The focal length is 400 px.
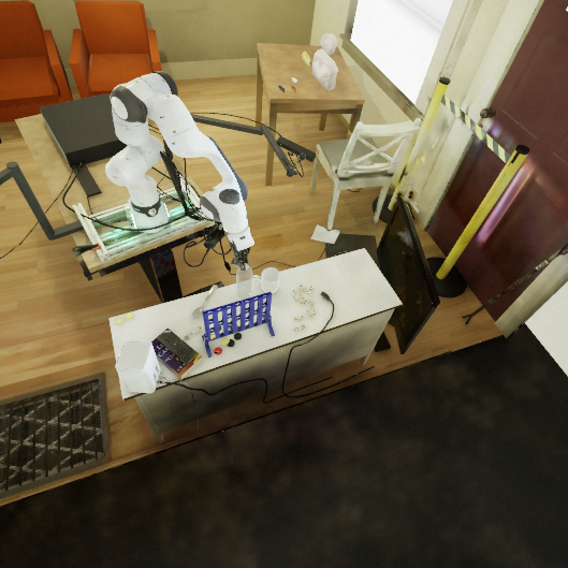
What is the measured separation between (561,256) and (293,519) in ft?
5.985

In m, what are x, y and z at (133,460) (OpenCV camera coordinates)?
(-0.685, 0.801, 1.919)

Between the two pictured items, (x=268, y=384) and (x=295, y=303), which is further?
(x=268, y=384)

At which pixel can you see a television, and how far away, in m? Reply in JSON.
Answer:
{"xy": [407, 261], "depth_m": 2.231}

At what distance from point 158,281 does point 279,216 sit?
1.226 metres

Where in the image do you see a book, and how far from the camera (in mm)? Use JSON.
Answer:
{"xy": [158, 347], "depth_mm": 1578}

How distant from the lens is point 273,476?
1943 mm

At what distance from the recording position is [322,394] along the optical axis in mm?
2163

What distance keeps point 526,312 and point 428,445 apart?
962mm

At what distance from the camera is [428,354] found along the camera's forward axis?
7.751 ft

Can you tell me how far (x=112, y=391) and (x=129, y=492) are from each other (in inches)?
19.43

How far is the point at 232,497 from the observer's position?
74.04 inches

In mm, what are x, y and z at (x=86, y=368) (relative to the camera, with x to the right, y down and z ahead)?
(-1033, 439, 2184)

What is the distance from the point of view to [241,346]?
163.7cm

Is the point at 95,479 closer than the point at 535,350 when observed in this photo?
Yes

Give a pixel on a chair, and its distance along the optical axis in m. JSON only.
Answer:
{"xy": [357, 171], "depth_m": 2.511}

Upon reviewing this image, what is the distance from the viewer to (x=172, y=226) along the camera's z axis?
1811 mm

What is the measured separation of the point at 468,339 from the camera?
8.086 ft

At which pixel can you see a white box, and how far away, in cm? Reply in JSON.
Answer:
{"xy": [135, 354], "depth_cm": 136.5}

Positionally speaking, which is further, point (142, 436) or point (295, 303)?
point (142, 436)

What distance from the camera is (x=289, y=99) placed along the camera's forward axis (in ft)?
8.486
